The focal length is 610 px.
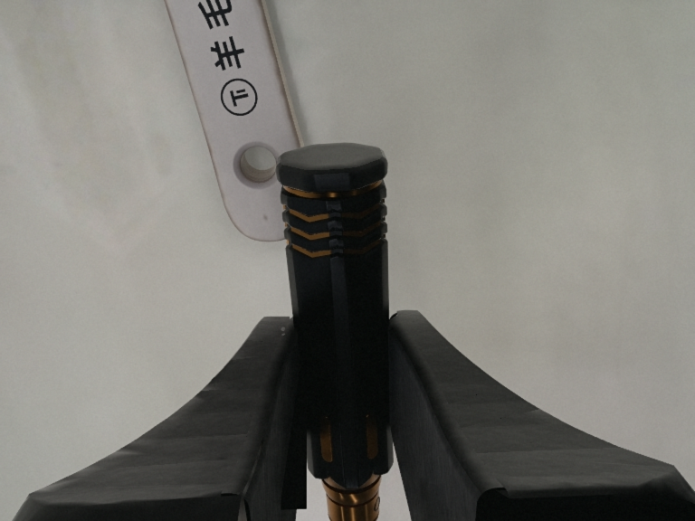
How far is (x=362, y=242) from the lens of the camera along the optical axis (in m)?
0.103

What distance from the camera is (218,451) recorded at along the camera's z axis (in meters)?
0.070

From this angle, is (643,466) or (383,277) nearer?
(643,466)

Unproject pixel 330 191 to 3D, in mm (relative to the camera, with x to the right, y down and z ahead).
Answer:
(-3, -11, 98)

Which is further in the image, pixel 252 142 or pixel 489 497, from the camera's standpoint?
pixel 252 142

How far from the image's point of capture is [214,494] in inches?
2.21

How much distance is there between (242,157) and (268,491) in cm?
11.3

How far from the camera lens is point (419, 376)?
9.2 cm

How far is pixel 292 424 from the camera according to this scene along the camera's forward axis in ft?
0.335

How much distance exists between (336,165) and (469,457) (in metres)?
0.051

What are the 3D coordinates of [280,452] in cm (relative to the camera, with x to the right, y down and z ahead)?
(-1.0, 2.8, 9.0)

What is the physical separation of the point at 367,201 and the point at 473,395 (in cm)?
3.5

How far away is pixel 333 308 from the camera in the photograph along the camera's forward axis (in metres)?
0.106

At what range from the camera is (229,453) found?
6.9 cm

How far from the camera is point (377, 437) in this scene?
12.1 centimetres

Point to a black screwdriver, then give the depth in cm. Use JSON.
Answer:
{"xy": [354, 281], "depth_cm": 10.5}

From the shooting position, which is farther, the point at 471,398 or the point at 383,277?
the point at 383,277
